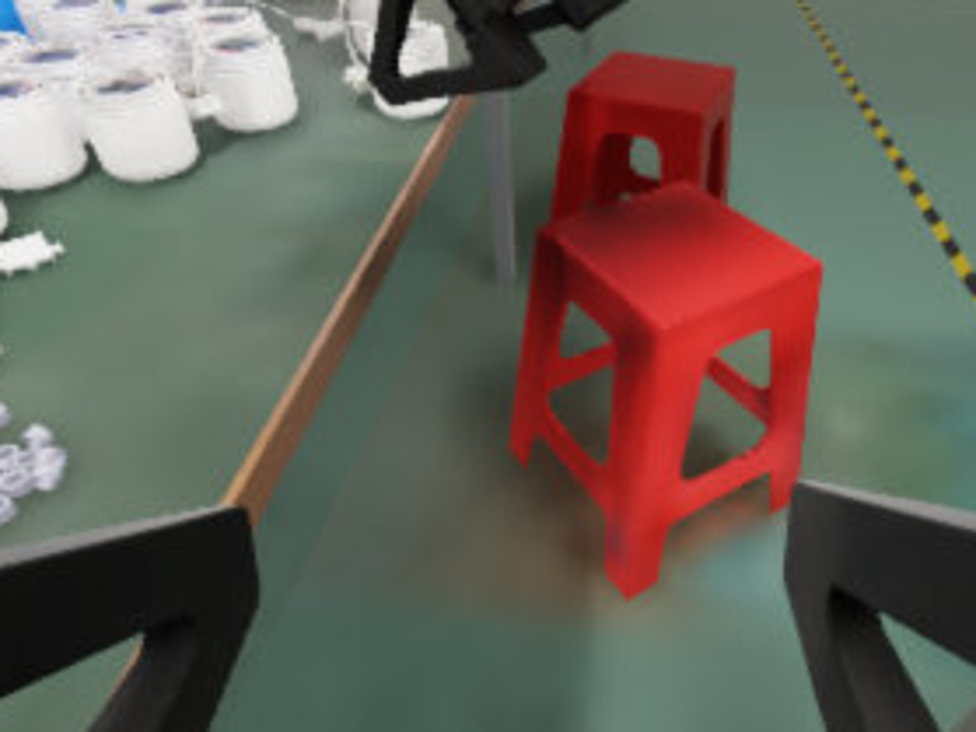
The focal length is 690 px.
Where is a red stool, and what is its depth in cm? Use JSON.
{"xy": [645, 295], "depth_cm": 84.2}
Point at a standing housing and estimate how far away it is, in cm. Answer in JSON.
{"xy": [236, 71], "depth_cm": 44.4}
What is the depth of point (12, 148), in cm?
38.5
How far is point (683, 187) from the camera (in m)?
1.059
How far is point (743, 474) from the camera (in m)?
1.067
